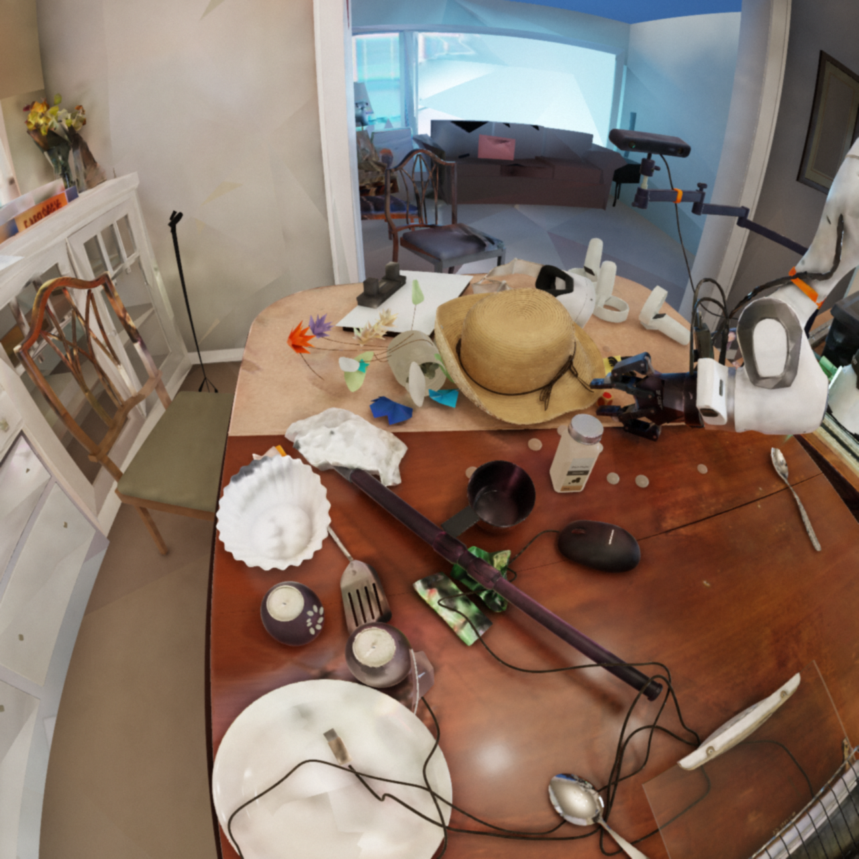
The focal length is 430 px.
is the straw hat at (553, 371) over 0.5 metres wide -> no
Which one's further back, the straw hat at (553, 371) or the dark candle holder at (378, 643)? -> the straw hat
the depth at the small dark container at (507, 497)? Answer in meters. -> 0.558 metres
